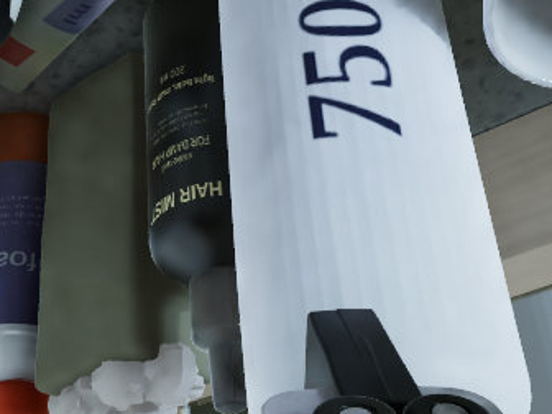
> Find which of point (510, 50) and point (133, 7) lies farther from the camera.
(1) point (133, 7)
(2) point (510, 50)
1
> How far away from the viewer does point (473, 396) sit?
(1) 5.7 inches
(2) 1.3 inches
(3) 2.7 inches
1
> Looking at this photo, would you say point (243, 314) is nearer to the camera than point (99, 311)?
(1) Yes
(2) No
1
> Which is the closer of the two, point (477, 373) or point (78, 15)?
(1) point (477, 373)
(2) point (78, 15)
1
